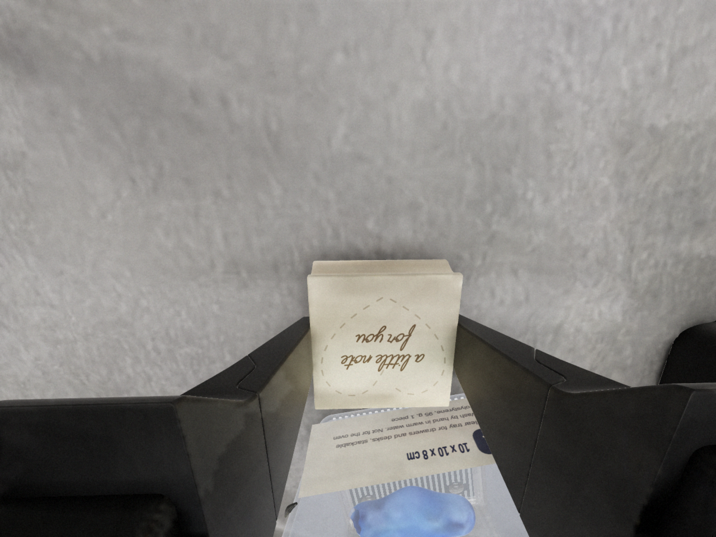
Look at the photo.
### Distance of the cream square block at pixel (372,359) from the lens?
Around 10.2 centimetres

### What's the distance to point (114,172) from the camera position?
Around 12.2 centimetres

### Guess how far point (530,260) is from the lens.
Around 13.4 centimetres

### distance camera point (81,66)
Around 11.0 centimetres

